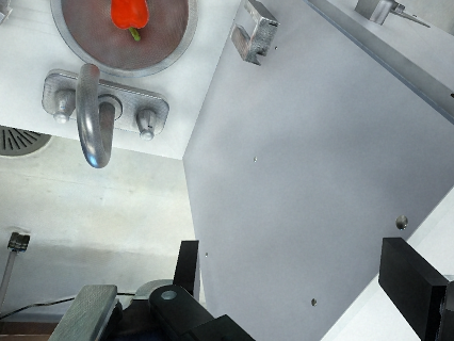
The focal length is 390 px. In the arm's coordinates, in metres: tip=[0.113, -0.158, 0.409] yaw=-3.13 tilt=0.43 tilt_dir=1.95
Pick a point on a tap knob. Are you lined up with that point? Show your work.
Tap knob: pixel (67, 97)
Where the gripper would land: (189, 4)
Offset right in the picture ≈ -0.153 m
Offset up in the picture ≈ -0.085 m
Picture right, in the arm's axes = (cos(yaw), sin(yaw)) = (cos(-3.13), sin(-3.13)) = (-1.000, -0.012)
Picture up, in the arm's axes = (-sin(yaw), cos(yaw)) = (0.012, -1.000)
Move = offset right × picture right + offset up × picture up = -0.153 × (-1.000, -0.012) + (-0.085) × (0.012, -1.000) = (0.152, 0.087) m
New position = tip + move = (0.113, -0.158) + (0.152, 0.087) = (0.265, -0.071) m
Distance to move = √(0.152² + 0.087²) = 0.175 m
Lined up (within 0.02 m)? 0.175 ≥ 0.02, so no
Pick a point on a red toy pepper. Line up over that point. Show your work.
Red toy pepper: pixel (122, 15)
Where the gripper would land: (189, 4)
Offset right in the picture ≈ -0.079 m
Offset up in the picture ≈ -0.012 m
Picture right, in the arm's axes = (cos(yaw), sin(yaw)) = (cos(-3.13), sin(-3.13)) = (-1.000, -0.012)
Picture up, in the arm's axes = (-sin(yaw), cos(yaw)) = (0.012, -1.000)
Move = offset right × picture right + offset up × picture up = -0.079 × (-1.000, -0.012) + (-0.012) × (0.012, -1.000) = (0.079, 0.013) m
New position = tip + move = (0.113, -0.158) + (0.079, 0.013) = (0.192, -0.145) m
Distance to move = √(0.079² + 0.013²) = 0.080 m
Already lined up (within 0.02 m)? 0.080 ≥ 0.02, so no
